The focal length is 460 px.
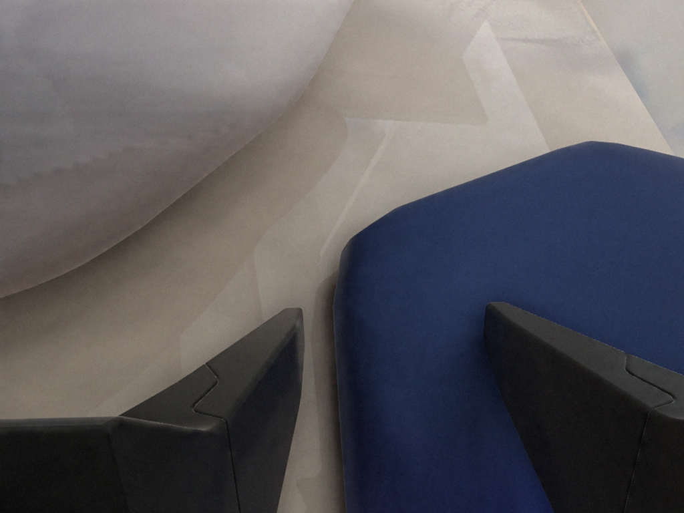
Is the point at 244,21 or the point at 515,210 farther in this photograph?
the point at 515,210

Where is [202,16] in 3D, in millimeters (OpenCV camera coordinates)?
(-22, -38, 73)

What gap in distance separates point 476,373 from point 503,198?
5.6cm

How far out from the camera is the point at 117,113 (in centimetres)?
6.6

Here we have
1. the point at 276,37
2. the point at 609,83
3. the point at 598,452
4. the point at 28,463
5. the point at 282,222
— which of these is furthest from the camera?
the point at 609,83

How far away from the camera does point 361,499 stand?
102mm

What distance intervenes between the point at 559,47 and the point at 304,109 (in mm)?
166

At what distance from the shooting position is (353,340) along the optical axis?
0.373ft

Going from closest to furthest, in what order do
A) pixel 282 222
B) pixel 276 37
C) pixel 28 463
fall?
pixel 28 463 → pixel 276 37 → pixel 282 222

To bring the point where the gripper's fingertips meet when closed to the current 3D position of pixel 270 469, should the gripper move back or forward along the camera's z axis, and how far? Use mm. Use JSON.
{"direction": "back", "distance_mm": 32}

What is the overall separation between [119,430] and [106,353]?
0.089 m

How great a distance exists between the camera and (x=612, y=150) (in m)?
0.166

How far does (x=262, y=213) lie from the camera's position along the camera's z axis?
0.146 metres

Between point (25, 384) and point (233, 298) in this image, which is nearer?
point (25, 384)

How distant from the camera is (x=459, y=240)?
122 millimetres

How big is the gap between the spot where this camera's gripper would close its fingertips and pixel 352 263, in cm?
2.2

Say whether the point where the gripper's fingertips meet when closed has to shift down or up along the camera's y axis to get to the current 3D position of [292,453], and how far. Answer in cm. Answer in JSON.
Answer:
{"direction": "down", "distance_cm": 3.4}

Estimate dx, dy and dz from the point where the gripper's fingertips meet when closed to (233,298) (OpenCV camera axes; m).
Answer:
(-0.043, -0.005, 0.020)

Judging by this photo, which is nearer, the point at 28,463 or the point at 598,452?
the point at 28,463

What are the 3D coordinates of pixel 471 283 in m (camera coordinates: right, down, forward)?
(0.033, 0.007, 0.116)

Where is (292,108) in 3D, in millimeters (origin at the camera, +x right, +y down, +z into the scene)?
(-19, -55, 170)

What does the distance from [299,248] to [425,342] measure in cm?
5.4

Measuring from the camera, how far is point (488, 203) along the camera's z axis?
133 mm

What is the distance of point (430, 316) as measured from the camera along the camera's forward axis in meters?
0.111

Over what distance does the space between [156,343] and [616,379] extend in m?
0.103

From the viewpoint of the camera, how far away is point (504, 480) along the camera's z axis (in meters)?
0.098

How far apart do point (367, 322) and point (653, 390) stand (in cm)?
6.2
